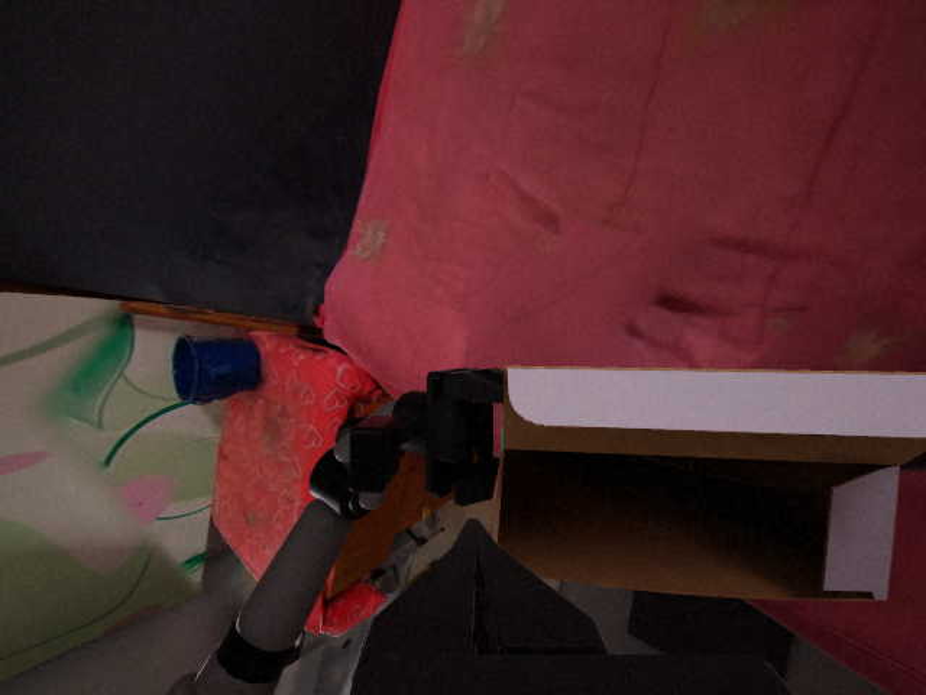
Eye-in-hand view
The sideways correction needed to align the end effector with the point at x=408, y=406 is 2.0 inches left.
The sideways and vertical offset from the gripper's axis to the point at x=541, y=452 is 2.6 inches right and 1.8 inches down.
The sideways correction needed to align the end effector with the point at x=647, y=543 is 3.7 inches right.
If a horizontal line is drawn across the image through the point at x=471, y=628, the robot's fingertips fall above it.
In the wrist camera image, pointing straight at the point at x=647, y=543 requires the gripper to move down.
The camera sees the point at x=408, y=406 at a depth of 12.3 inches.
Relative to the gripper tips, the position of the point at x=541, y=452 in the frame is higher.
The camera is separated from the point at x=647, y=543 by 7.3 inches.
